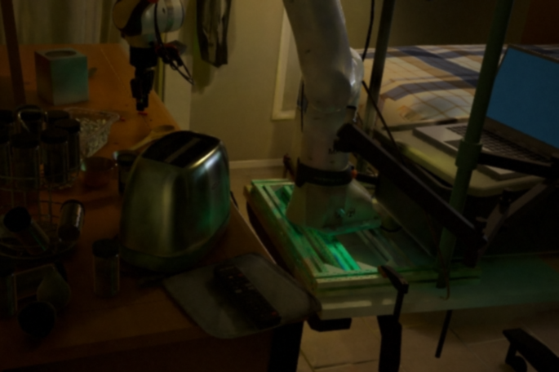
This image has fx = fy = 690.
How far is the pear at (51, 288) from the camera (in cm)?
104.5
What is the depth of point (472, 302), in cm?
146.0
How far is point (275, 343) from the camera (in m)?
1.717
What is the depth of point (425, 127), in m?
1.760
